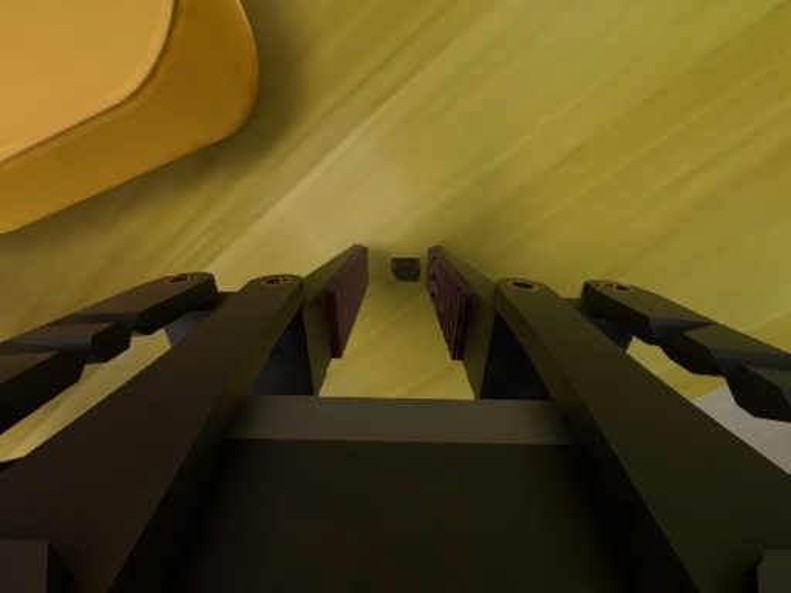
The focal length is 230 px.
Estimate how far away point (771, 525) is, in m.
0.012
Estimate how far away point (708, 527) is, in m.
0.012
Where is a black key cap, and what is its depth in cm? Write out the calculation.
Pixel: (403, 266)
Edges: (391, 270), (421, 270)
Apparent size = 421 - 391 = 30 px
Physical size ≈ 1.8 cm
Distance from the camera = focal length · physical size / apparent size = 230 · 1.8 / 30 = 13.8 cm
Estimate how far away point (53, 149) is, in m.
0.084
